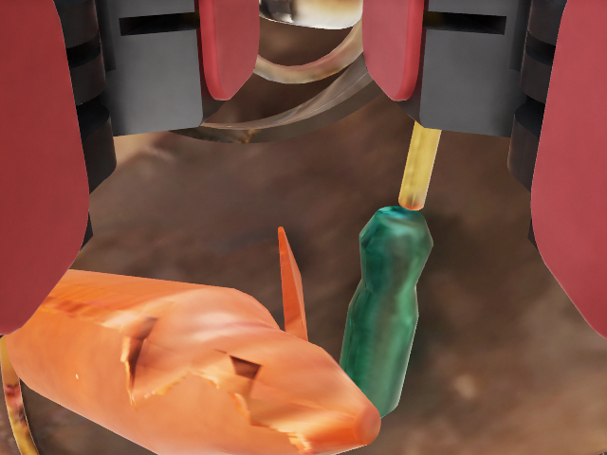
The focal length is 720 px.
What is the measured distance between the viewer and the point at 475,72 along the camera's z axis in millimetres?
120

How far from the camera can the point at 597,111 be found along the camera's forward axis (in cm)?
7.1

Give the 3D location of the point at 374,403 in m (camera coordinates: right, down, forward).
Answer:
(0.025, 0.062, 0.251)

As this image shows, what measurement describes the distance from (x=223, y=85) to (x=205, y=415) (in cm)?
7.8

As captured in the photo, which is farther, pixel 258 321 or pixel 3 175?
pixel 258 321

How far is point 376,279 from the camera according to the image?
231mm

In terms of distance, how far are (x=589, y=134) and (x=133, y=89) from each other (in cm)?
7.7

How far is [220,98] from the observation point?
0.432ft

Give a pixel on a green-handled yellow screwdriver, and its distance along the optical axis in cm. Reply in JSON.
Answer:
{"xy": [378, 355], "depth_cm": 24.1}

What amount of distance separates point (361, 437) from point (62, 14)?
0.096 metres

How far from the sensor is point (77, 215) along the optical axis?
0.086 meters

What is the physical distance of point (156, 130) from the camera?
12.7cm

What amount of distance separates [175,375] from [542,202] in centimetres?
11.0

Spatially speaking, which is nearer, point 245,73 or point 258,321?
point 245,73

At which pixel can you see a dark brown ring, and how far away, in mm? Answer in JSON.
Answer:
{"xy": [354, 79], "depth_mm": 206}

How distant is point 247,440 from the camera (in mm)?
156

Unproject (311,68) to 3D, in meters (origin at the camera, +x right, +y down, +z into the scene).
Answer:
(0.002, -0.046, 0.206)

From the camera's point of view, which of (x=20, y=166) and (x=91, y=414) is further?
(x=91, y=414)

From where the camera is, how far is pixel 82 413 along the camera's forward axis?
0.212m
